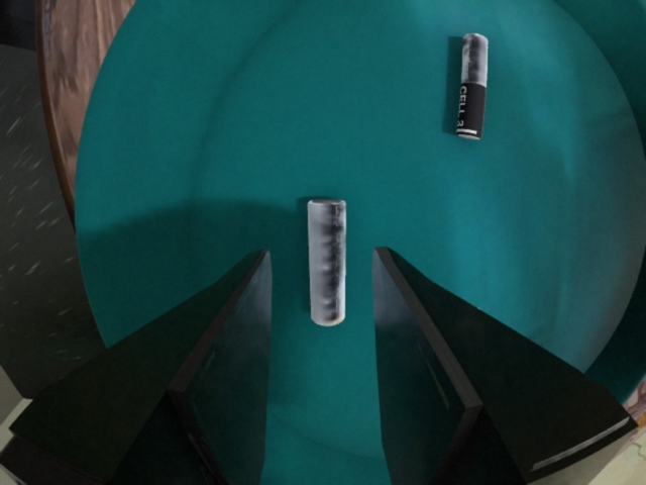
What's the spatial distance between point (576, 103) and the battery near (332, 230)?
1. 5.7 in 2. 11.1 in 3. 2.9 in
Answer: 1. 5.7 in
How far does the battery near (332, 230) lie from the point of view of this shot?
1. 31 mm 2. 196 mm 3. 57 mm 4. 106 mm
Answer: 4. 106 mm
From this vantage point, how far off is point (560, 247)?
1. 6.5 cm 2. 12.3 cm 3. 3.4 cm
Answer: 2. 12.3 cm
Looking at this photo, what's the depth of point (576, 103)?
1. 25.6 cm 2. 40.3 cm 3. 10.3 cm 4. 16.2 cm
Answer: 3. 10.3 cm
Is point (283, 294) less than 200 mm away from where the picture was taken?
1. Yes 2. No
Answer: 1. Yes
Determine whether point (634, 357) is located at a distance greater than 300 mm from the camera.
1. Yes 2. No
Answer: 2. No
